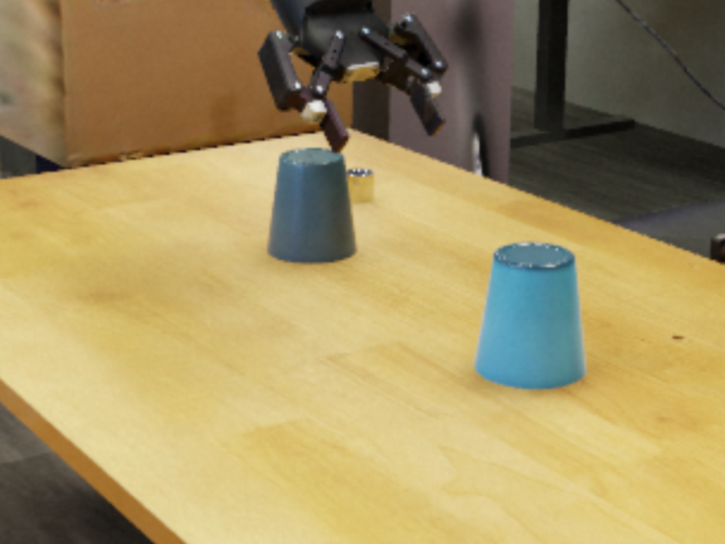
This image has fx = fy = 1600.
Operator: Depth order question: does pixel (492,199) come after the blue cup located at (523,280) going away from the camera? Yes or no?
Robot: yes
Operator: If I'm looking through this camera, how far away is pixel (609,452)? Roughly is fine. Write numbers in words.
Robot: three feet
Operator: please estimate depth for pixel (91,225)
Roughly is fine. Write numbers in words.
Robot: five feet
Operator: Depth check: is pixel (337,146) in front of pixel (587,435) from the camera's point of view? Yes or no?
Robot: no
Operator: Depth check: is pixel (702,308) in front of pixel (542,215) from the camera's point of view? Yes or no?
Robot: yes
